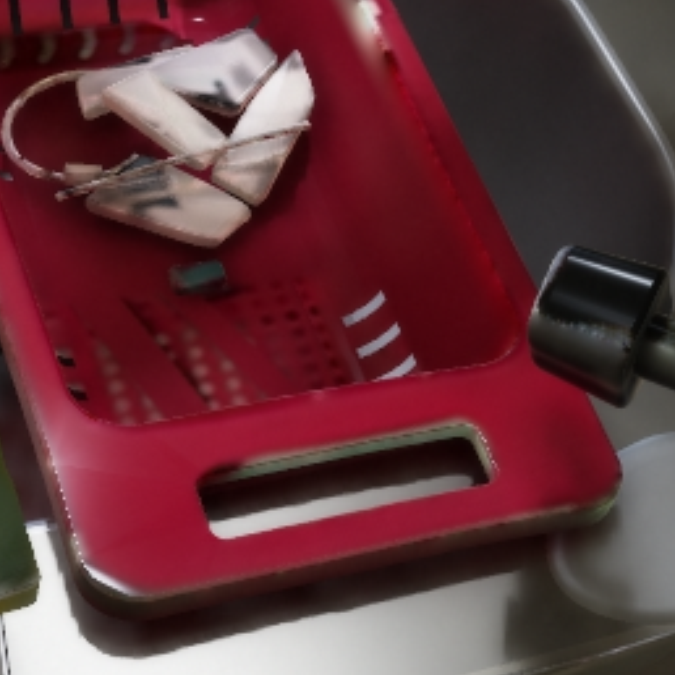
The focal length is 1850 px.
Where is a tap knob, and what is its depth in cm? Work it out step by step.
Pixel: (584, 333)
Edge pixels: (571, 384), (623, 256)
Size in the image = sqrt((623 - 571)^2 + (384 - 256)^2) = 138 px
Actual size ≈ 4.3 cm
Distance from the camera = focal length * actual size / size in the image = 1850 * 4.3 / 138 = 57.6 cm
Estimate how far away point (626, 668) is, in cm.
58.0
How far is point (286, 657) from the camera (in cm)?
60.1
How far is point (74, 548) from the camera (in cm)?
59.1
